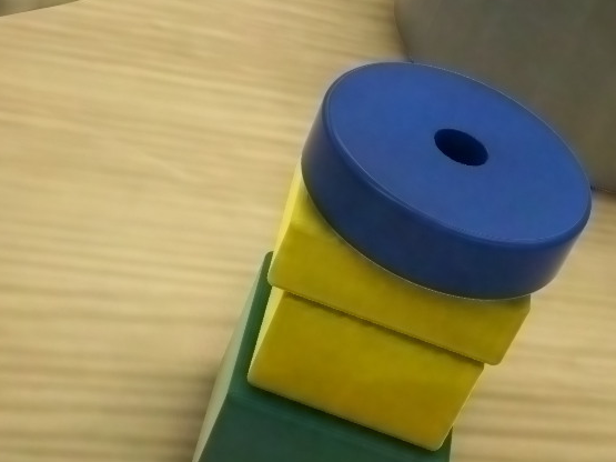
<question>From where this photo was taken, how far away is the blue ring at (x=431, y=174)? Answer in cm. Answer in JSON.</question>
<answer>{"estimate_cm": 19.9}</answer>
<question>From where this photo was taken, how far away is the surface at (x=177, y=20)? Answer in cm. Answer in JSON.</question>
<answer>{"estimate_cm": 33.2}</answer>
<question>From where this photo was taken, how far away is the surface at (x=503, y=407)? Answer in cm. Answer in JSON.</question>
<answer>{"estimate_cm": 27.2}</answer>
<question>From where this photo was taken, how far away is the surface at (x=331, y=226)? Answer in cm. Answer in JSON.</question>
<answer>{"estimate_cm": 20.0}</answer>
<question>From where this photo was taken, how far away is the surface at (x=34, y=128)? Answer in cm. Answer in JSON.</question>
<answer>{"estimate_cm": 28.8}</answer>
